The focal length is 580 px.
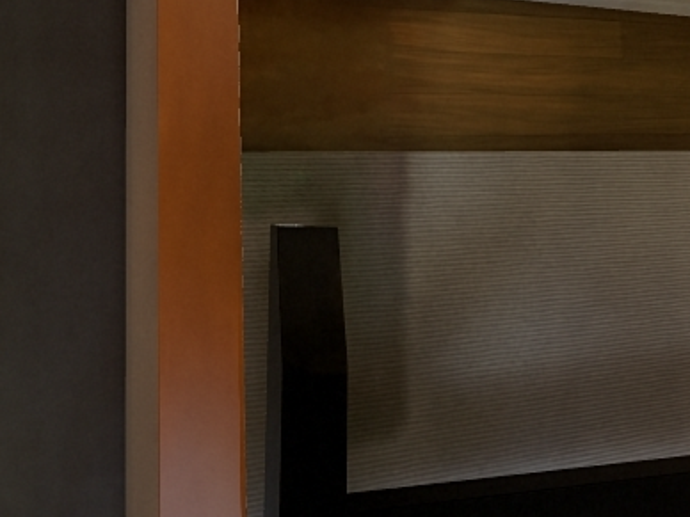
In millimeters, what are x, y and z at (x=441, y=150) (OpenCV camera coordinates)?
(120, -155, 775)

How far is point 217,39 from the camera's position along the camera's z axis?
155mm

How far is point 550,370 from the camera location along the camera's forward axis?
2.867 feet

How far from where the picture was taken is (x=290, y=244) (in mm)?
589

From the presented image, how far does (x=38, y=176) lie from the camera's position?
296 mm

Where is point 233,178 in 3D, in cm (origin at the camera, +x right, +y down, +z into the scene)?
(-3.3, -2.5, 16.1)

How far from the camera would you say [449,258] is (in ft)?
2.595

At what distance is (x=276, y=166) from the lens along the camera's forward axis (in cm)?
67.8

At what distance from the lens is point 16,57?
282 mm

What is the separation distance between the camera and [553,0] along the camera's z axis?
0.818 metres

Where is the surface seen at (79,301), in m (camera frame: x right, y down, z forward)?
(-0.151, 0.020, 0.315)

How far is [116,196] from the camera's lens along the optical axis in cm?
31.5
